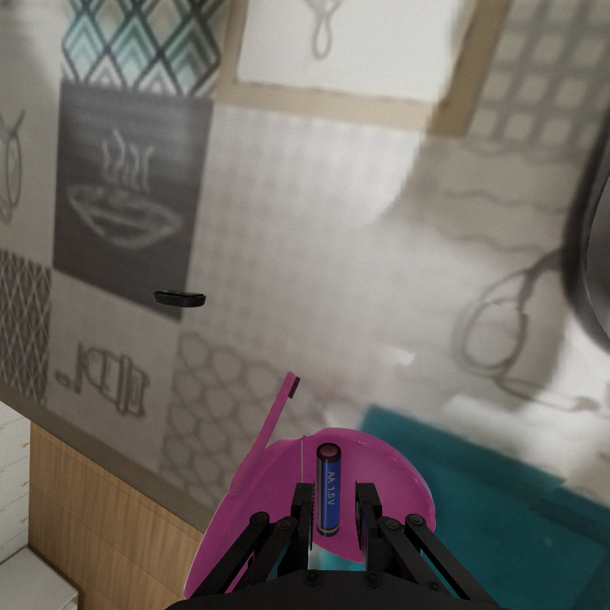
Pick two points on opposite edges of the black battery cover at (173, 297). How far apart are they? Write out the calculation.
Real size ≈ 2.9 cm
Edge pixels: (153, 295), (204, 302)
Size in the image = √((204 - 153)² + (302 - 295)²) = 51 px
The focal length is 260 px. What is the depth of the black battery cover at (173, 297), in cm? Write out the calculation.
Depth = focal length × real size / size in the image = 260 × 2.9 / 51 = 14.8 cm
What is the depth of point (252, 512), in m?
0.123
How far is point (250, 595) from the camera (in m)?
0.067
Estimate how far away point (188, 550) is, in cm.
142.7
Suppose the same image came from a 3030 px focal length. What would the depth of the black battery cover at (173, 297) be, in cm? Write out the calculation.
Depth = focal length × real size / size in the image = 3030 × 2.9 / 51 = 172.3 cm
